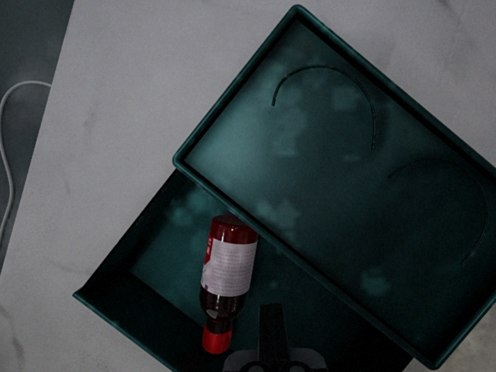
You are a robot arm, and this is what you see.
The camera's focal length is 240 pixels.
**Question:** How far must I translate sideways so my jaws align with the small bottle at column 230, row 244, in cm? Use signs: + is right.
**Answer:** -3.0

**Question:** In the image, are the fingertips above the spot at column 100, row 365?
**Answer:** yes

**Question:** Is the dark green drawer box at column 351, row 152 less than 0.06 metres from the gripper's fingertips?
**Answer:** no

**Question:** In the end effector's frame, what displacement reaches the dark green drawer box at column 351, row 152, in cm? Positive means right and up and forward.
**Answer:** 6.0, 8.6, 5.8

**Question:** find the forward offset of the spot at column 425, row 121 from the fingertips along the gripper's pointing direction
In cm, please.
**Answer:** 5.5

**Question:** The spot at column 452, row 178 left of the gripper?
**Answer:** no

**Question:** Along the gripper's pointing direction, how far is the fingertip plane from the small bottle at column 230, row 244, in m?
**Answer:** 0.079

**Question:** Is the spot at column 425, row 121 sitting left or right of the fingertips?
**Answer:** right

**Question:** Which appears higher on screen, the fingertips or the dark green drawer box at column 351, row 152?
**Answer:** the dark green drawer box at column 351, row 152

